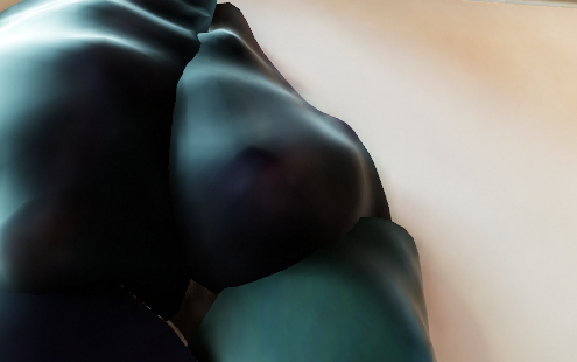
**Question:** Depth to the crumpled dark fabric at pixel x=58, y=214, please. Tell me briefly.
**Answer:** That's 7.5cm.

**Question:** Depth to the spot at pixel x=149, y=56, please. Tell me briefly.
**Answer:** That's 12.8cm.

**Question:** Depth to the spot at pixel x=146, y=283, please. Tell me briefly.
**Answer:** That's 9.9cm.

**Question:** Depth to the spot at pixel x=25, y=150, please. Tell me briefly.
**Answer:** That's 8.2cm.

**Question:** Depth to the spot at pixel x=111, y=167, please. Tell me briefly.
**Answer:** That's 9.2cm.

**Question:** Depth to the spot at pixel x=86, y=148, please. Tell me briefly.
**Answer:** That's 8.8cm.

